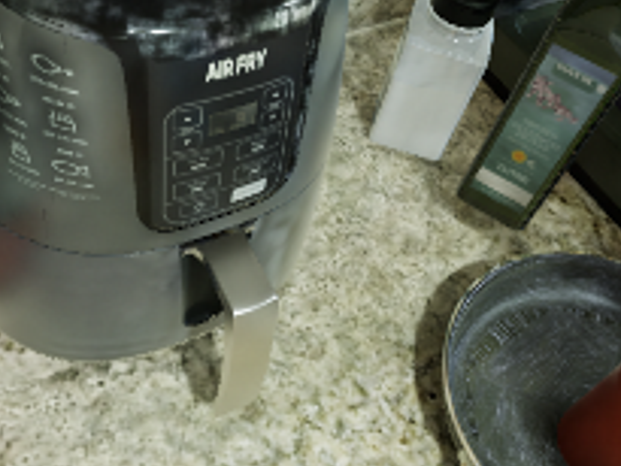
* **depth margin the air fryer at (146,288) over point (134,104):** 11 centimetres
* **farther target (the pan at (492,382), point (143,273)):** the pan at (492,382)
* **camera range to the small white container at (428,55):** 69 centimetres
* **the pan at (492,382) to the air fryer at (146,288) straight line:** 31 centimetres
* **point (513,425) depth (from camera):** 63 centimetres
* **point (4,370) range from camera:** 57 centimetres
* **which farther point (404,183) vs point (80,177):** point (404,183)
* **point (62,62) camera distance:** 36 centimetres
